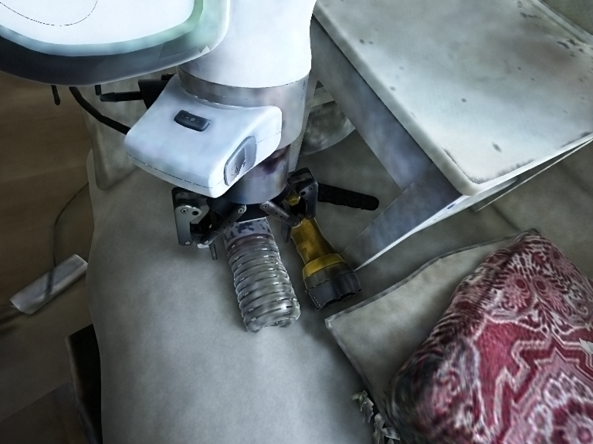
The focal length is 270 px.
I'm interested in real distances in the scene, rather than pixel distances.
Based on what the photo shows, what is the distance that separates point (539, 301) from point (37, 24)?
0.45 m

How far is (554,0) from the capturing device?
0.31 m

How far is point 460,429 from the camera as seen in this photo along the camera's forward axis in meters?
0.22

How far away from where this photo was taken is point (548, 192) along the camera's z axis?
17.17 inches

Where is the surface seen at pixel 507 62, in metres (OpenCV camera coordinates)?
(0.199, -0.150, 0.258)

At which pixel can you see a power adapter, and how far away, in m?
(26, 300), 0.656 m

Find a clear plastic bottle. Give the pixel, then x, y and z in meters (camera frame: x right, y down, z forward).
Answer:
(272,284), at (-0.027, 0.071, 0.312)

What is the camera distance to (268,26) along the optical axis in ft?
0.45

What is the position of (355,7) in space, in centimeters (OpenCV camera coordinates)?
(5.6, -20.5, 26.1)

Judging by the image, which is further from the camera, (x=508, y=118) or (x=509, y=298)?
(x=509, y=298)

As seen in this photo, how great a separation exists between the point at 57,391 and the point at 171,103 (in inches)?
22.73

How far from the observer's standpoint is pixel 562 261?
36.7 centimetres

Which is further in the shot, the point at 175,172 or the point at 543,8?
the point at 543,8

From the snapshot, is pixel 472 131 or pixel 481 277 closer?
pixel 472 131

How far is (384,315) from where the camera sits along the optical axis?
1.047 feet

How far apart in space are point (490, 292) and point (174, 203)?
34.3 cm

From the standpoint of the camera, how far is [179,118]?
0.16m

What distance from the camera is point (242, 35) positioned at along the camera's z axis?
0.14m

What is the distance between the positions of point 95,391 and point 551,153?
705 mm

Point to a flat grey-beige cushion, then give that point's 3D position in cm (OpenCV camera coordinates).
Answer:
(384, 336), at (9.8, 12.8, 30.4)
